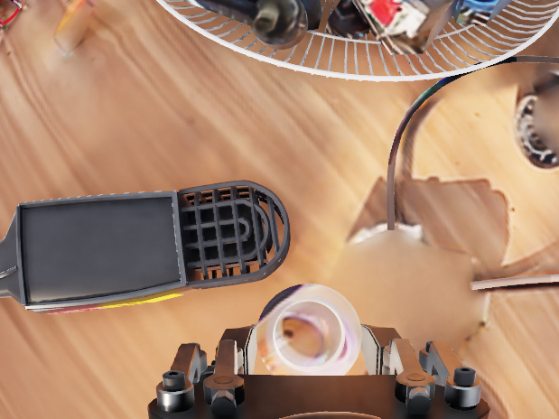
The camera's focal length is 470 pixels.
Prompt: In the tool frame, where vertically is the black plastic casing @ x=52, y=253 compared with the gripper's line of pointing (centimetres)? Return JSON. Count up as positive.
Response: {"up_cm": 3.7}

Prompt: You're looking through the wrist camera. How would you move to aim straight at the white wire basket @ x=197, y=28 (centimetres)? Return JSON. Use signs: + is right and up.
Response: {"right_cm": -6.3, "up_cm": 16.6}

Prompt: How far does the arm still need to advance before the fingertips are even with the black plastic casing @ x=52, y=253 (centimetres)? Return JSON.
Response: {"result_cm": 1.2}

